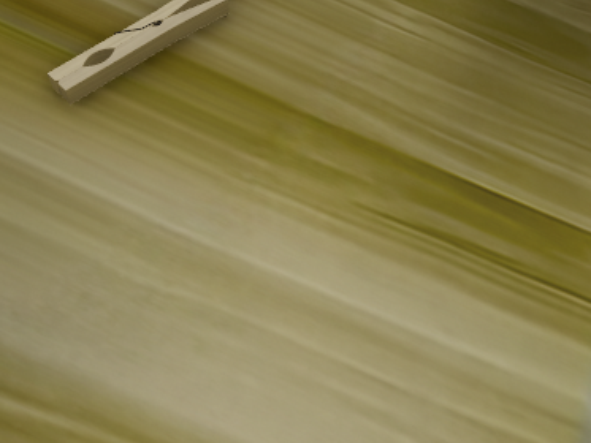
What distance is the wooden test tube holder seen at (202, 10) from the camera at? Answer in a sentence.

Looking through the camera, the wooden test tube holder seen at (202, 10) is about 0.389 metres away.

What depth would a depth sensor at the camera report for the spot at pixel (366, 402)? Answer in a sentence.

The z-distance from the camera to the spot at pixel (366, 402) is 0.306 metres.

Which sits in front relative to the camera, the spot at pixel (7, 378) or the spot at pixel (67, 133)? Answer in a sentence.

The spot at pixel (7, 378) and the spot at pixel (67, 133) differ in depth, and the closer of them is the spot at pixel (7, 378).

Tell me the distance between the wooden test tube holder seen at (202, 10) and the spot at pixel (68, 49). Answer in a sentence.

Taking depth into account, the wooden test tube holder seen at (202, 10) and the spot at pixel (68, 49) are 0.070 metres apart.

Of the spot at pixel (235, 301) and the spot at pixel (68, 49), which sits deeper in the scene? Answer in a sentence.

Of the pair the spot at pixel (235, 301) and the spot at pixel (68, 49), the one farther out is the spot at pixel (68, 49).

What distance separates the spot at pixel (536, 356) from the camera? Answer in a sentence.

By my estimate, the spot at pixel (536, 356) is 0.318 metres from the camera.

